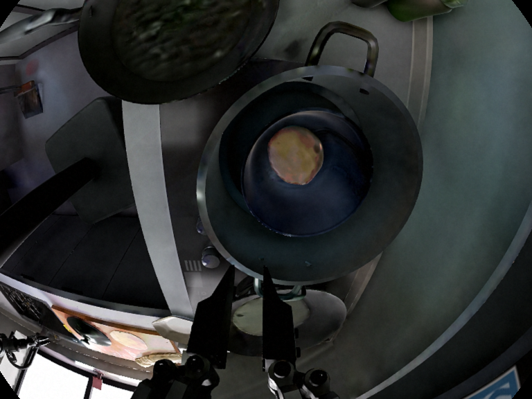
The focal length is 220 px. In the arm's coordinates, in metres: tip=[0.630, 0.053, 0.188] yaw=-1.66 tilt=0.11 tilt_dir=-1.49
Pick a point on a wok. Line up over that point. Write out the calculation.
Wok: pixel (262, 18)
Where the gripper would land: (244, 178)
Offset right in the picture ≈ 0.031 m
Offset up in the picture ≈ 0.218 m
Picture right, in the arm's axes = (cos(yaw), sin(yaw)) = (cos(-1.66), sin(-1.66)) = (-0.089, -0.996)
Picture up, in the arm's axes = (-sin(yaw), cos(yaw)) = (0.996, -0.089)
Move = offset right · picture right + offset up · picture up = 0.031 · (-0.089, -0.996) + 0.218 · (0.996, -0.089) = (0.214, -0.050) m
Goal = tip + move = (0.630, 0.053) + (0.214, -0.050) = (0.844, 0.003) m
Distance to move = √(0.214² + (-0.050)²) = 0.220 m
Lined up before the move (within 0.02 m)? 0.220 ≥ 0.02, so no
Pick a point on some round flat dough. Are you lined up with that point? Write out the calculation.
Round flat dough: pixel (305, 156)
Where the gripper would land: (244, 178)
Offset right in the picture ≈ 0.086 m
Offset up in the picture ≈ 0.008 m
Picture right, in the arm's axes = (cos(yaw), sin(yaw)) = (cos(-1.66), sin(-1.66)) = (-0.089, -0.996)
Picture up, in the arm's axes = (-sin(yaw), cos(yaw)) = (0.996, -0.089)
Move = offset right · picture right + offset up · picture up = 0.086 · (-0.089, -0.996) + 0.008 · (0.996, -0.089) = (0.000, -0.086) m
Goal = tip + move = (0.630, 0.053) + (0.000, -0.086) = (0.630, -0.033) m
Distance to move = √(0.000² + (-0.086)²) = 0.086 m
Lined up (within 0.02 m)? 0.086 ≥ 0.02, so no
